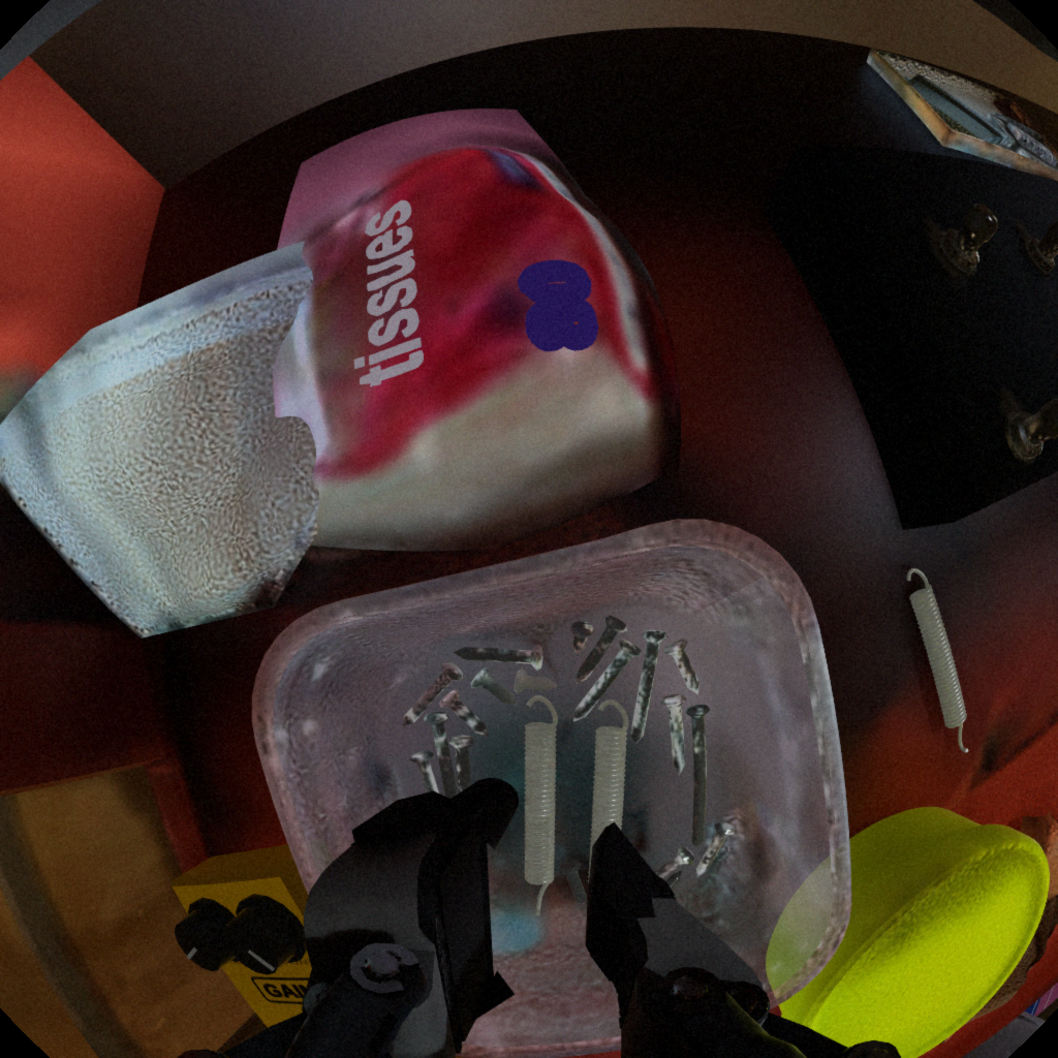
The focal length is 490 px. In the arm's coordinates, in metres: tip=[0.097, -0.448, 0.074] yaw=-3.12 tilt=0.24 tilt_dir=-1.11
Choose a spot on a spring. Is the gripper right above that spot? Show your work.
Spring: pixel (545, 789)
Going straight down, the gripper lands at: (551, 823)
Error right in the picture ≈ -0.002 m
Error up in the picture ≈ 0.011 m
Picture right, in the arm's axes = (cos(yaw), sin(yaw)) = (cos(-3.12), sin(-3.12)) = (-1.000, -0.022)
Picture up, in the arm's axes = (-sin(yaw), cos(yaw)) = (0.022, -1.000)
Move = error right × picture right + error up × picture up = -0.002 × (-1.000, -0.022) + 0.011 × (0.022, -1.000) = (0.002, -0.011) m
Target = tip + move = (0.097, -0.448) + (0.002, -0.011) = (0.099, -0.459) m
Length of the move = √(0.002² + (-0.011)²) = 0.011 m
Lined up (within 0.02 m)? 0.011 < 0.02, so yes
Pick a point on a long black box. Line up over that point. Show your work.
Long black box: pixel (940, 250)
Going straight down, the gripper lands at: (551, 823)
Error right in the picture ≈ 0.121 m
Error up in the picture ≈ 0.157 m
Picture right, in the arm's axes = (cos(yaw), sin(yaw)) = (cos(-3.12), sin(-3.12)) = (-1.000, -0.022)
Picture up, in the arm's axes = (-sin(yaw), cos(yaw)) = (0.022, -1.000)
Move = error right × picture right + error up × picture up = 0.121 × (-1.000, -0.022) + 0.157 × (0.022, -1.000) = (-0.118, -0.160) m
Target = tip + move = (0.097, -0.448) + (-0.118, -0.160) = (-0.021, -0.608) m
Length of the move = √((-0.118)² + (-0.160)²) = 0.199 m
Lined up to begin with (within 0.02 m)? 0.199 ≥ 0.02, so no
